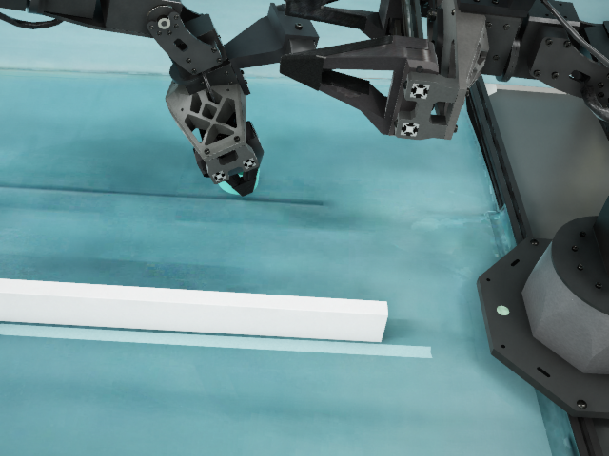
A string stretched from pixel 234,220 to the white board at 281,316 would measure 16.1 cm.
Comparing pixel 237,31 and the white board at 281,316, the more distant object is pixel 237,31.
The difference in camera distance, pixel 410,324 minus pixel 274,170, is -14.2 cm.
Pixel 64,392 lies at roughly 65.4 cm from the camera.
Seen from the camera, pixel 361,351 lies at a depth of 71.3 cm.
